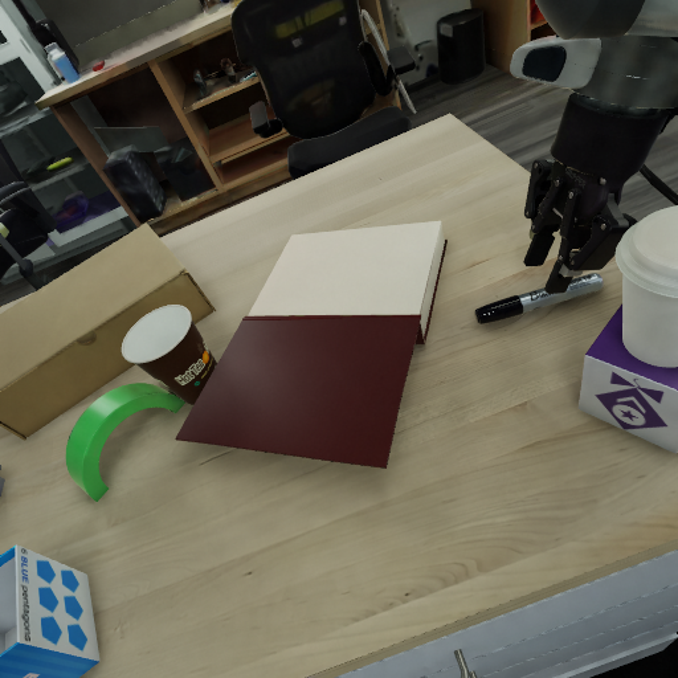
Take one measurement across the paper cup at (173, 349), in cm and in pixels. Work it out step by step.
True size ~ 8.0 cm
Endpoints: (153, 378), (193, 323)
Size in the image = sqrt((193 - 153)**2 + (378 - 323)**2) = 68 px
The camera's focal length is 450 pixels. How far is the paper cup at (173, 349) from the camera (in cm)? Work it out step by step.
Distance = focal length * true size / size in the image = 450 * 8.0 / 68 = 52.9 cm
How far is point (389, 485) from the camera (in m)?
0.43
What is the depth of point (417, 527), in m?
0.40
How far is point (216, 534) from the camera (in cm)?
45.3
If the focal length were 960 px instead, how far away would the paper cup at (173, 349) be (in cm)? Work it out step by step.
Distance = focal length * true size / size in the image = 960 * 8.0 / 68 = 112.9 cm
